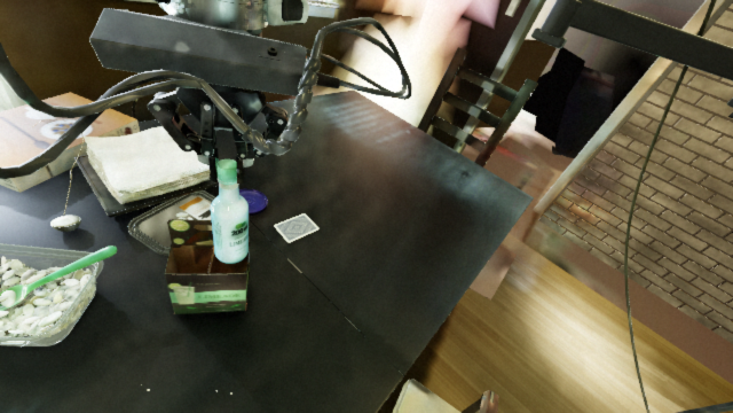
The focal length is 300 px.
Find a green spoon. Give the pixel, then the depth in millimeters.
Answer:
(20, 293), 425 millimeters

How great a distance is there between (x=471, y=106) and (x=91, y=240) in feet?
4.884

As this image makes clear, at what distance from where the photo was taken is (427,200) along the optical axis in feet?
3.105

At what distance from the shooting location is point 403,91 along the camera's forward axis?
0.306 m

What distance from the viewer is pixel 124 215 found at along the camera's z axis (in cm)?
61.6

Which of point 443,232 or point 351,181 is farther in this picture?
point 351,181

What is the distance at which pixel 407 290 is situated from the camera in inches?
26.04

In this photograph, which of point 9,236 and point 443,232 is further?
point 443,232

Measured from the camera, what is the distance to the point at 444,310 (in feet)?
2.130

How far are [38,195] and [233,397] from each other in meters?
0.571

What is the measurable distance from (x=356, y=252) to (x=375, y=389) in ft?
0.942

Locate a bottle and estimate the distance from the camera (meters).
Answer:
(229, 203), 0.392 meters

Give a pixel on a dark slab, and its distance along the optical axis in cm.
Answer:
[85, 164], 63.9 cm

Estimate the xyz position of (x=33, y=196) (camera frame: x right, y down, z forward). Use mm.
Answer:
(-657, -19, 593)

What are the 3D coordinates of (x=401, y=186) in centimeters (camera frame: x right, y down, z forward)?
(11.2, -6.4, 96.5)

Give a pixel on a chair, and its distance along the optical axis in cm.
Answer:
(487, 148), 146.7 cm

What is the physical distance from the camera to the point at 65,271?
442 mm

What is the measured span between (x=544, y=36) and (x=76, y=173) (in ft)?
2.959

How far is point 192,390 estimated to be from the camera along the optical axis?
43.0cm

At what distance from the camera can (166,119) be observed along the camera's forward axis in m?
0.306

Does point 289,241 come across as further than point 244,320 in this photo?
Yes
